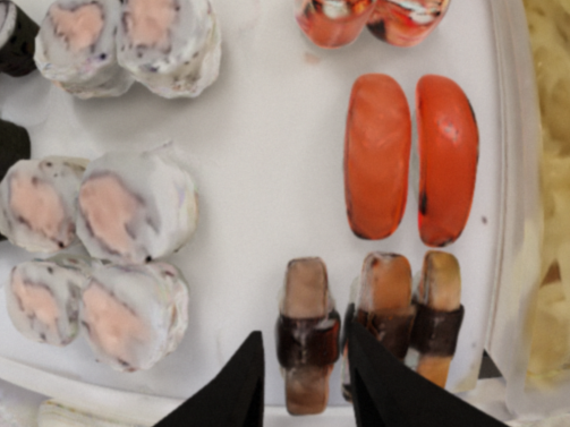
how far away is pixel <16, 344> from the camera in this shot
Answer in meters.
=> The camera is 0.154 meters from pixel <16, 344>.
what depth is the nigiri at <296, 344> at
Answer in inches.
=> 4.8 inches from the camera.
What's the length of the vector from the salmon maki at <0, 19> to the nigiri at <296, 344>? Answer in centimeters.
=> Best guess: 19.5 centimeters.
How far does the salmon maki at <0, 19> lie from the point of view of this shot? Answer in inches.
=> It's roughly 4.5 inches from the lens.
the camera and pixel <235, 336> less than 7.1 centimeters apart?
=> Nope.
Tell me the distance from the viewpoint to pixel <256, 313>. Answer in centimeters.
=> 14.8 centimeters, roughly.
